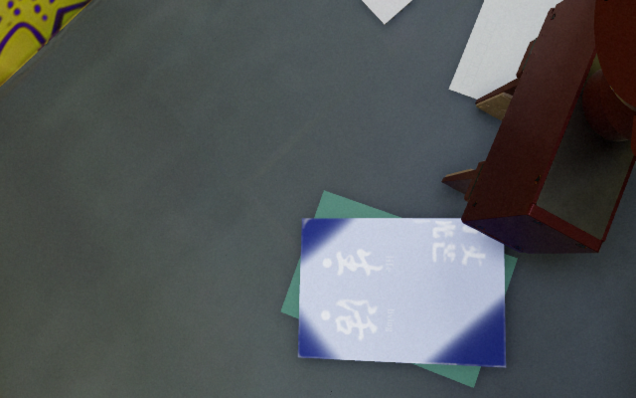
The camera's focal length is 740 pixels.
**Question:** Tell me which of the point at [587, 23] and the postcard @ [327, 210] is more distant from the lens.
[A] the point at [587, 23] [B] the postcard @ [327, 210]
**Answer:** B

**Question:** Report the depth difference of the point at [342, 382] with respect to the point at [481, 168].
[A] 88 millimetres [B] 57 millimetres
**Answer:** A

**Question:** Give an estimate of the distance between the point at [56, 125] and the postcard @ [327, 210].
[A] 132 millimetres [B] 231 millimetres
**Answer:** B

**Question:** Report the depth value at the point at [310, 303].
[A] 1100 millimetres [B] 527 millimetres
**Answer:** B

